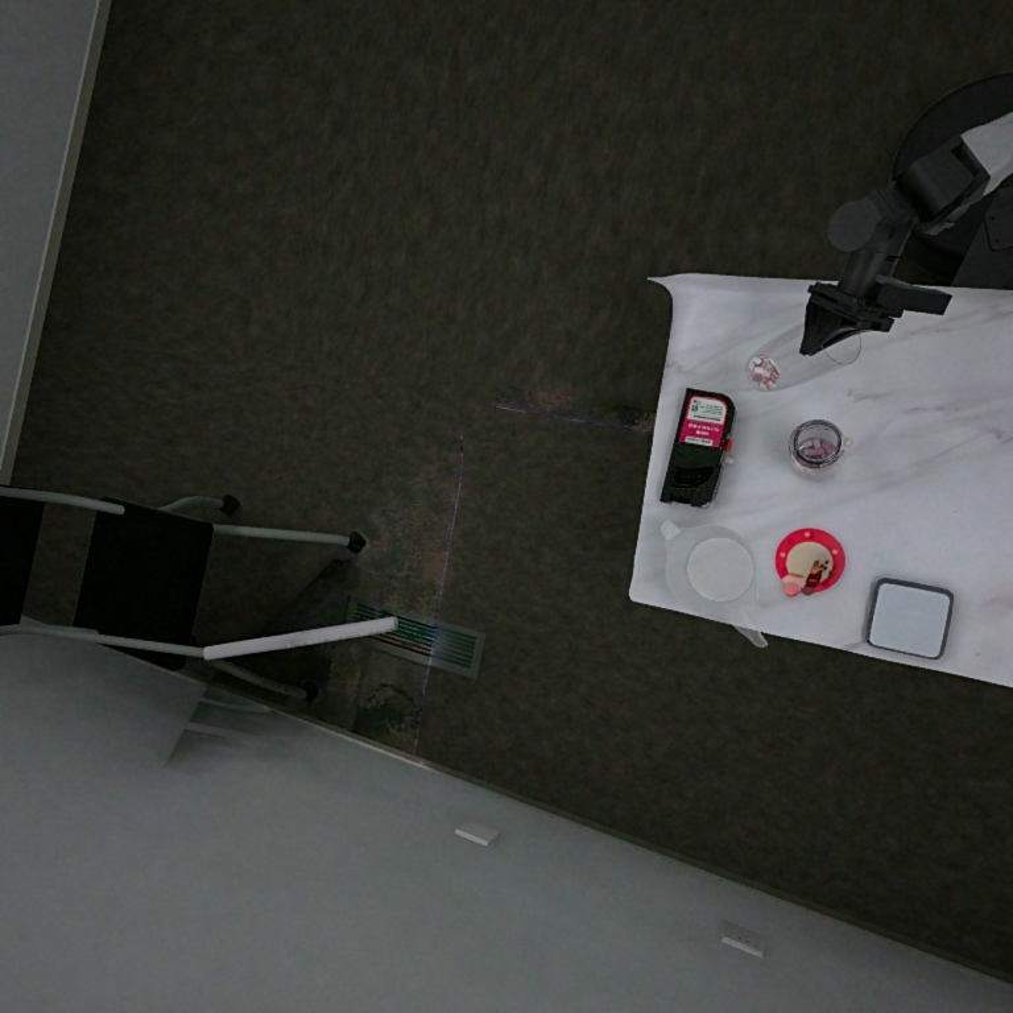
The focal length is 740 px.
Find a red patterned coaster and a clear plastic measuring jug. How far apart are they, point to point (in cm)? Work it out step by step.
Red patterned coaster: pixel (805, 570), depth ≈ 130.3 cm
Clear plastic measuring jug: pixel (719, 566), depth ≈ 136.1 cm
Gap across the image ≈ 13.4 cm
Depth gap = 136.1 − 130.3 = 5.8 cm
Straight-line distance = √(gap across the image² + depth gap²) = √(13.4² + 5.8²) = 14.6 cm
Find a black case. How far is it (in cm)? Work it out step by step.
Location: (686, 464)
Edges: (688, 504), (714, 393)
Span in the image = √((714 − 688)² + (504 − 393)²) = 114 px
Actual span ≈ 20.9 cm
Depth = focal length × actual span / span in the image = 740 × 20.9 / 114 = 135.7 cm
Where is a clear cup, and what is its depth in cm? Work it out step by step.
Location: (780, 369)
Edges: (791, 327), (813, 379)
Span in the image = √((813 − 791)² + (379 − 327)²) = 56 px
Actual span ≈ 8.3 cm
Depth = focal length × actual span / span in the image = 740 × 8.3 / 56 = 109.7 cm
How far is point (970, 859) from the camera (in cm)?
178.2
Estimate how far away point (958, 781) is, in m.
1.804
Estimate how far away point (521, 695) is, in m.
2.239
